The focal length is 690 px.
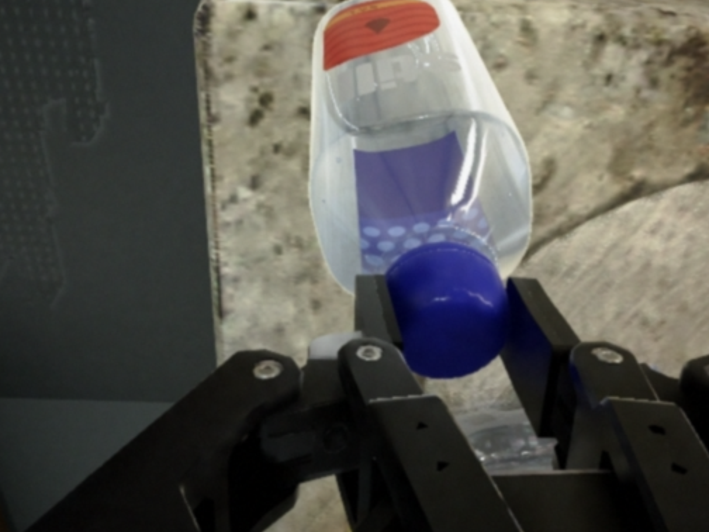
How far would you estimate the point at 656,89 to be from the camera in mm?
334

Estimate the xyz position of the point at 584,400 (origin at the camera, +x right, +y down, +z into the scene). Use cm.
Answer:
(3.9, 2.3, 11.7)

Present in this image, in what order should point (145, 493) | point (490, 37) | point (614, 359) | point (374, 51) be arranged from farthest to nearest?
1. point (490, 37)
2. point (374, 51)
3. point (614, 359)
4. point (145, 493)

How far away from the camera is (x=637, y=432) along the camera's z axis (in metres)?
0.098

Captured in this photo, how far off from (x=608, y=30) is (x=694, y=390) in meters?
0.242

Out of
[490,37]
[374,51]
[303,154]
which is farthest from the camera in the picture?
[303,154]

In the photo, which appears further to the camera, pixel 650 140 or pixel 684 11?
pixel 650 140

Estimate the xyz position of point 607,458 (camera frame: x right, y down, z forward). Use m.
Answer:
(0.038, 0.029, 0.105)

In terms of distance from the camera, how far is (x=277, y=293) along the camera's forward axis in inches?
15.95

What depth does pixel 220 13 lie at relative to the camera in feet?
1.010

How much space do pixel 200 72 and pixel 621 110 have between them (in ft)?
0.675

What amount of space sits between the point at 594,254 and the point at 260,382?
0.313 m

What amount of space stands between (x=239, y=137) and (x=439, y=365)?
0.214m

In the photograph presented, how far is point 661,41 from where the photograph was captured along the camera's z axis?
12.61 inches

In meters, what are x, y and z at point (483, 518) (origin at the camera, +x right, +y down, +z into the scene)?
(0.015, 0.029, 0.080)

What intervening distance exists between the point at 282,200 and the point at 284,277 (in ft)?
0.171

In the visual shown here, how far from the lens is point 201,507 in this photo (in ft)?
0.335

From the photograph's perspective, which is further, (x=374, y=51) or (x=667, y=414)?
(x=374, y=51)

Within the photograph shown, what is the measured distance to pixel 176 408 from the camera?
0.345ft

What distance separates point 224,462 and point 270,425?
0.050 feet

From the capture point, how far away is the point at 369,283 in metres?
0.161

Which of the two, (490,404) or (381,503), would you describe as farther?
(490,404)

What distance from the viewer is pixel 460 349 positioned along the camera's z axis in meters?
0.163
